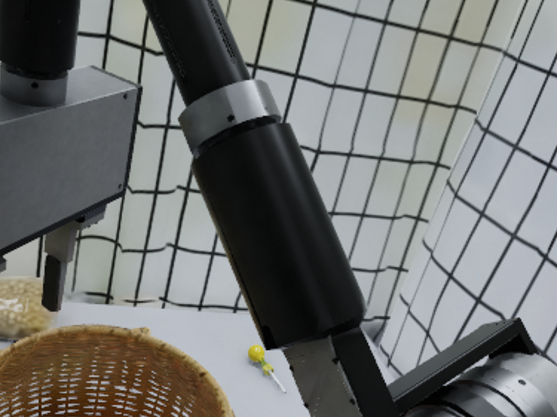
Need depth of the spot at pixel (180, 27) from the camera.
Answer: About 0.289 meters
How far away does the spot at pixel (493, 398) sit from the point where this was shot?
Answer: About 0.311 meters
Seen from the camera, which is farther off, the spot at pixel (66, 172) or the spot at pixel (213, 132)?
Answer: The spot at pixel (66, 172)
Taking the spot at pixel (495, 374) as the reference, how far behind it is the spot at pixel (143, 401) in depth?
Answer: About 0.273 meters
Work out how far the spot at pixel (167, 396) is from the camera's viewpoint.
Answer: About 0.593 meters
